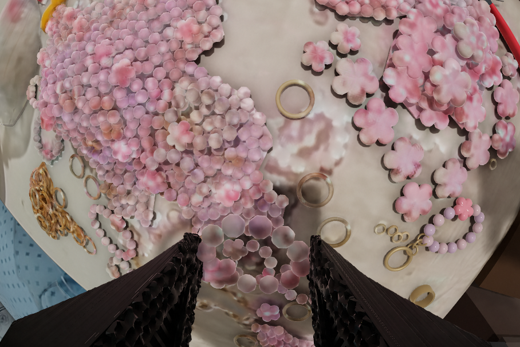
(1) Which way is the small translucent bag at pixel (7, 86) from the hand, and how far along each of the hand's axes? Use a full sentence.
Solution: The three-part move needed to put the fingertips on the small translucent bag at pixel (7, 86) is 26.1 cm to the left, 7.9 cm up and 8.9 cm forward.
(2) Estimate the left/right move needed to align the gripper with the large pink flower bead at pixel (346, 82). Use a full sentence.
Solution: For the fingers to line up with the large pink flower bead at pixel (346, 82), the hand should shift 4.9 cm to the right.
(3) How far is the large pink flower bead at pixel (346, 82) in front of your fingers, counting only the gripper's forward direction? Use a full sentence.
Solution: The large pink flower bead at pixel (346, 82) lies ahead of the gripper tips, along the gripper axis, by 6.3 cm.
